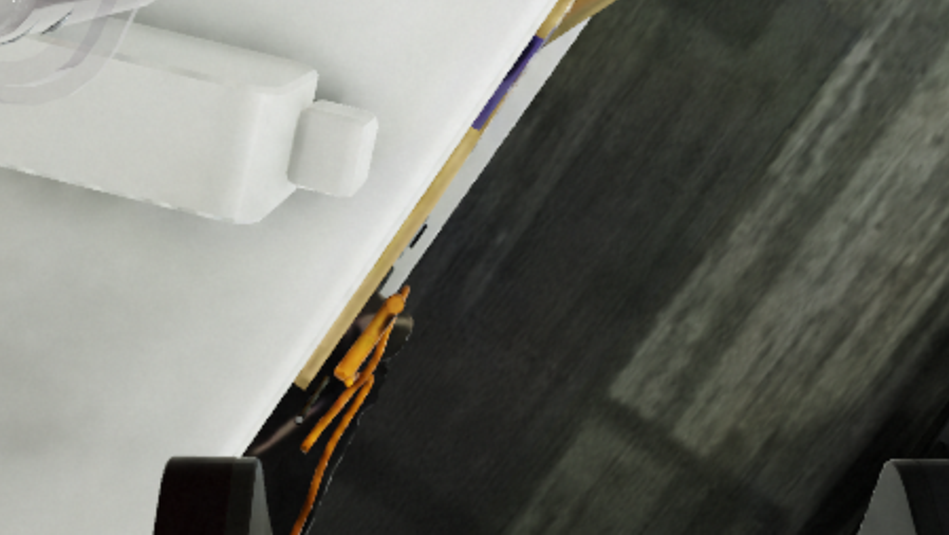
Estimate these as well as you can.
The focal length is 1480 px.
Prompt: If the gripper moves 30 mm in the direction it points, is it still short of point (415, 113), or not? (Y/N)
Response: Y

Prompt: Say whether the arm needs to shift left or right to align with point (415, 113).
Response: left

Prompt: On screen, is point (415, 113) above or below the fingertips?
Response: above

